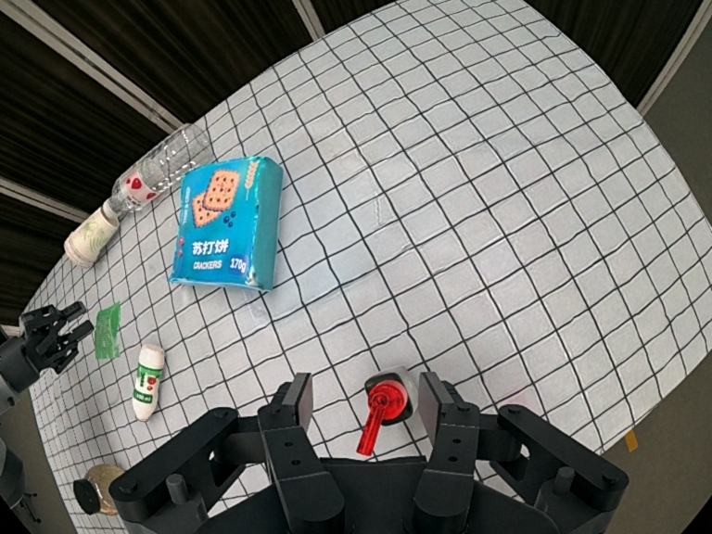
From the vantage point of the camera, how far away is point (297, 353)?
0.375 m

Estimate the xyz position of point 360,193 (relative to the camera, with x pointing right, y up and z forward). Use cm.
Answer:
(0.5, 8.7, 39.1)

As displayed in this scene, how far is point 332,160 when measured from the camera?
1.345 feet

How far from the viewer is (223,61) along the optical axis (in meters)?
0.776

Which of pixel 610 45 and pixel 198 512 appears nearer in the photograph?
pixel 198 512

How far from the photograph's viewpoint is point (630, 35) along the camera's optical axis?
1.544ft

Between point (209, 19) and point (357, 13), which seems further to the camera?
point (357, 13)

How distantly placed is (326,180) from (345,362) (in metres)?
0.219

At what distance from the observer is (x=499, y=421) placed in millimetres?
104

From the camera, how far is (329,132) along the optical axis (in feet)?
1.377

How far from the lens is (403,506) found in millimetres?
64

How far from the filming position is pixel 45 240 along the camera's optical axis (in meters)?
0.783

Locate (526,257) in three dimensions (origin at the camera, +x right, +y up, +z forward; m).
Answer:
(0.183, 0.010, 0.330)

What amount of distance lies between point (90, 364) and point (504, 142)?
0.760 m

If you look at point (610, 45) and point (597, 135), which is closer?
point (597, 135)

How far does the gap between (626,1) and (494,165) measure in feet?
2.094

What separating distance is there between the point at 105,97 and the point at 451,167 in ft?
2.801

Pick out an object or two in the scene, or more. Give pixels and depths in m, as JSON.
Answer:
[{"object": "clear plastic water bottle", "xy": [171, 160], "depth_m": 0.420}, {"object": "blue cracker box", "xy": [228, 212], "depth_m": 0.377}, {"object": "flat green packet", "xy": [101, 341], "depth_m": 0.466}]
